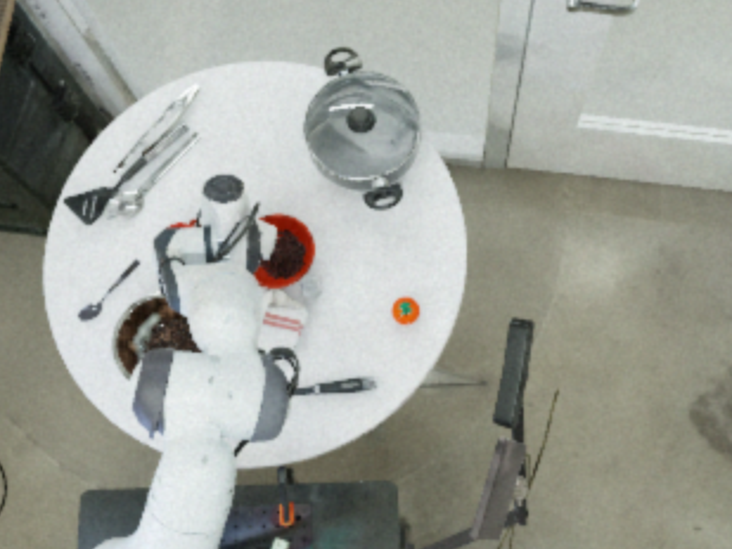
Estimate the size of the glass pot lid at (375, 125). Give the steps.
Real size ≈ 24.6 cm
Edges: (303, 125), (421, 125)
Apparent size = 421 − 303 = 118 px
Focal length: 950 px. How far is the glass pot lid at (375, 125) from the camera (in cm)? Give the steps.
Distance = focal length × real size / apparent size = 950 × 24.6 / 118 = 198.1 cm
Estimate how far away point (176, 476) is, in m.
1.218
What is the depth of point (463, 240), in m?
2.022
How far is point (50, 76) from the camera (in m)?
2.378
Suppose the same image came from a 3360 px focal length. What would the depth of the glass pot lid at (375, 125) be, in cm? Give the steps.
Distance = focal length × real size / apparent size = 3360 × 24.6 / 118 = 700.5 cm
